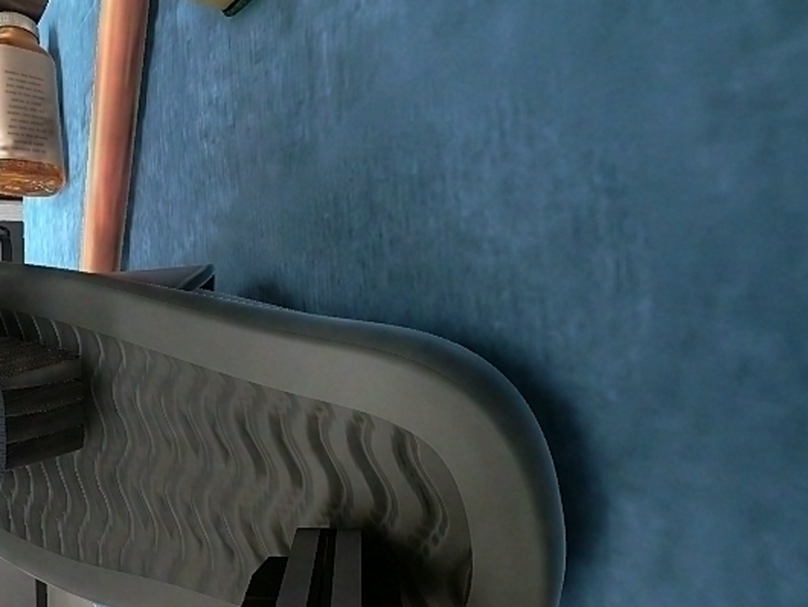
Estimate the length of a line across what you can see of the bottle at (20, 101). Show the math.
True span ≈ 16.9 cm
Edges: (17, 27), (25, 196)
Apparent span = √((25 - 17)² + (196 - 27)²) = 169 px
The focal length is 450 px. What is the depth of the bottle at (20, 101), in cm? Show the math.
Distance = focal length · true span / apparent span = 450 · 16.9 / 169 = 45.0 cm
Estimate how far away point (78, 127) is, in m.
0.406
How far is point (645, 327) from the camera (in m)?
0.088
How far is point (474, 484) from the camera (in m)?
0.084
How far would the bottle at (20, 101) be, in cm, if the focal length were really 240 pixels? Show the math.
Distance = focal length · true span / apparent span = 240 · 16.9 / 169 = 24.0 cm
